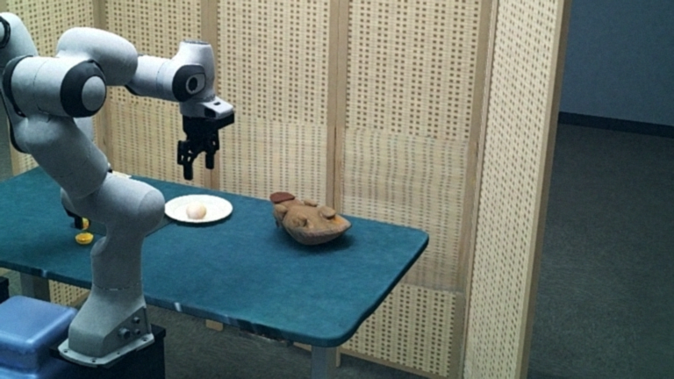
- Depth estimate for the brown plush capybara at x=324, y=228, please. Use a full sentence.
- In camera coordinates, the brown plush capybara at x=324, y=228 has a depth of 265 centimeters.
- How far into the scene is the point at x=11, y=39, counting from the camera? Use a full sentence.
- From the lens, the point at x=11, y=39 is about 228 centimeters away.
- What's the spatial distance between the point at x=366, y=24 and the brown plush capybara at x=324, y=228? Use a full sentence.
- The distance of the point at x=366, y=24 from the brown plush capybara at x=324, y=228 is about 72 centimeters.
- Going by depth from the camera, is the point at x=490, y=328 the nearer one relative to the point at x=452, y=182? Return a boolean.
- True
- Let me know the depth of the point at x=351, y=147. Use a full sentence.
- The point at x=351, y=147 is at a depth of 315 centimeters.
- What is the distance between the camera and the point at x=370, y=132? Use a full sentence.
- The point at x=370, y=132 has a depth from the camera of 310 centimeters.
- What's the depth of the point at x=486, y=366 in this frame? Use a full sentence.
- The distance from the camera to the point at x=486, y=366 is 240 centimeters.
